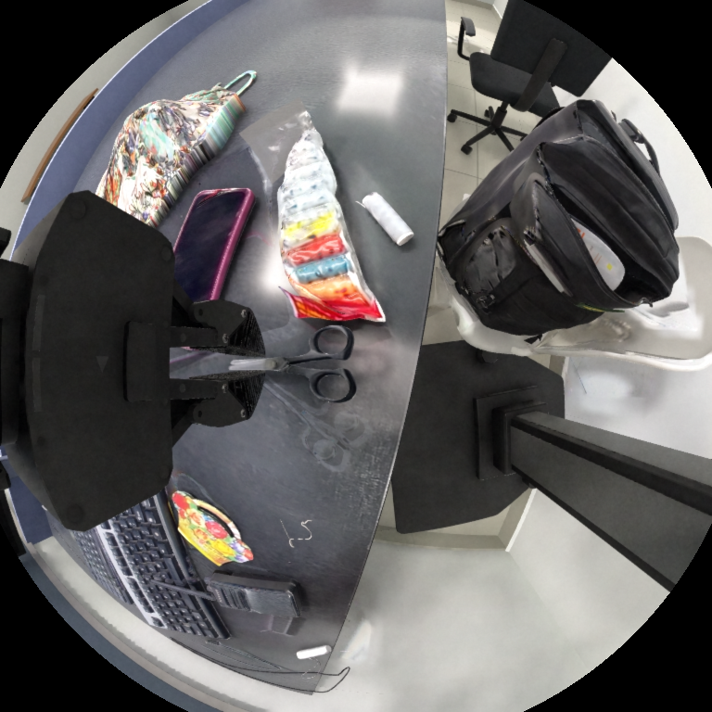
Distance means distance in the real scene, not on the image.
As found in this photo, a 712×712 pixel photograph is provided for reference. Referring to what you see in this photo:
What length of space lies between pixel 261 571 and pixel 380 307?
321 mm

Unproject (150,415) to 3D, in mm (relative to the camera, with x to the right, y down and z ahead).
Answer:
(-59, 17, 61)

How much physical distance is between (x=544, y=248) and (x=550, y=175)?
0.087 metres

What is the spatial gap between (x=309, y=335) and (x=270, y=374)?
0.167ft

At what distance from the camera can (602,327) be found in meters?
0.412

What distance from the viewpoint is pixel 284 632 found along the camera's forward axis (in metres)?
0.229

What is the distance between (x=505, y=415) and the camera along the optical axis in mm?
599

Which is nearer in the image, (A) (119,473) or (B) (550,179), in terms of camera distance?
(A) (119,473)

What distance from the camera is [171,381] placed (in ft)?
0.283

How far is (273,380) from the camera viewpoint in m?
0.239

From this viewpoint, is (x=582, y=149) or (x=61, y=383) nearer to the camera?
(x=61, y=383)

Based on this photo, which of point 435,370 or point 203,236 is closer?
point 203,236

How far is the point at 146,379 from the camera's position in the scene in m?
0.058

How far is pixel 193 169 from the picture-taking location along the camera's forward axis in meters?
0.249

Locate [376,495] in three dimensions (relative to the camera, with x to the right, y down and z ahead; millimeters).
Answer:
(19, 129, 228)

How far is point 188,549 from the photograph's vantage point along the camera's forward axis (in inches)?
9.52

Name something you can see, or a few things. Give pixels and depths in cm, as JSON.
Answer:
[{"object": "flowery yellow cutout", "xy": [196, 533], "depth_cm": 23.9}, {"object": "black backpack", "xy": [549, 172], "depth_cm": 19.4}, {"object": "black handled scissors", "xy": [277, 363], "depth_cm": 20.8}, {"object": "office chair", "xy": [509, 93], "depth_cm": 56.8}, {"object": "multicoloured printed fabric", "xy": [195, 135], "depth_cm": 21.9}]

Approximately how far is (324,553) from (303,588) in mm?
69
